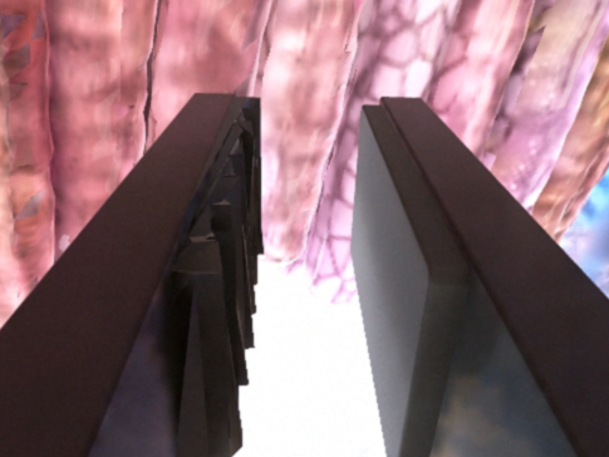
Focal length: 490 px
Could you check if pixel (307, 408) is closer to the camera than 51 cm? yes
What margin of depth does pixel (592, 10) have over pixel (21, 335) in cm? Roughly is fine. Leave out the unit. 7
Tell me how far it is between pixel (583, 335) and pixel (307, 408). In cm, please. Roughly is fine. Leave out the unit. 28
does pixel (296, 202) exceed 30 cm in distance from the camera no
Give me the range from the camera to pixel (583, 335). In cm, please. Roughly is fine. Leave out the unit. 3
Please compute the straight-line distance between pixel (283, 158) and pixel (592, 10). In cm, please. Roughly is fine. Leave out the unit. 7
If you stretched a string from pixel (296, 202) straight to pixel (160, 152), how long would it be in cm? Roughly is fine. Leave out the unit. 6
